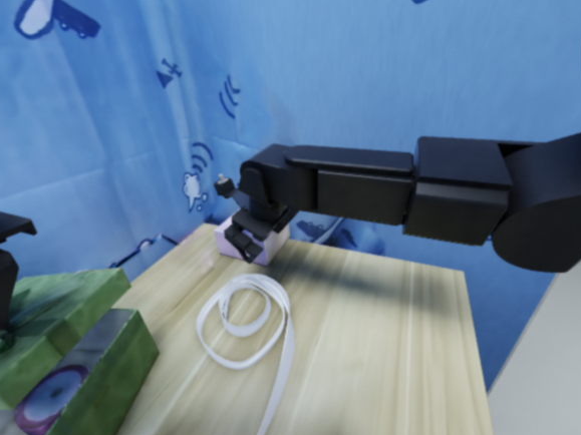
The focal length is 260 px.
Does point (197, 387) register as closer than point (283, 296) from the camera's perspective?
Yes

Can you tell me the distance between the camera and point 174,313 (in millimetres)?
448

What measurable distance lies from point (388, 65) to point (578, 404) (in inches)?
52.47

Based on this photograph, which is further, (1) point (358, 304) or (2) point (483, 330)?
(2) point (483, 330)

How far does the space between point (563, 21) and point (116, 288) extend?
628 millimetres

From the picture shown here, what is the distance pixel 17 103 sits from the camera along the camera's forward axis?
33.2 cm

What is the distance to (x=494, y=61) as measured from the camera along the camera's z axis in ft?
1.191

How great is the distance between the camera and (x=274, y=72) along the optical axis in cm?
44.9

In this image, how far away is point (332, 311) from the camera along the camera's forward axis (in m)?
0.435

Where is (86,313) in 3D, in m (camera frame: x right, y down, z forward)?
(-0.218, 0.102, 0.272)

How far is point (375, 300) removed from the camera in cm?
45.0

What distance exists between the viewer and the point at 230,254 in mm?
570

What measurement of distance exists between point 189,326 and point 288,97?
42.6 cm

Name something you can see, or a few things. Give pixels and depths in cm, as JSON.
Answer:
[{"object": "long white strip", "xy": [227, 292], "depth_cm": 47.2}]

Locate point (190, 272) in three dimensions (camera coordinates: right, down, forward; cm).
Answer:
(-21.1, 11.4, 54.0)

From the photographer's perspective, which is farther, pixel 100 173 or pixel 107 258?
pixel 107 258

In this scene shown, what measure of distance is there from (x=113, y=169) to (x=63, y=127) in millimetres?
96

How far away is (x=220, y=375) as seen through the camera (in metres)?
0.353
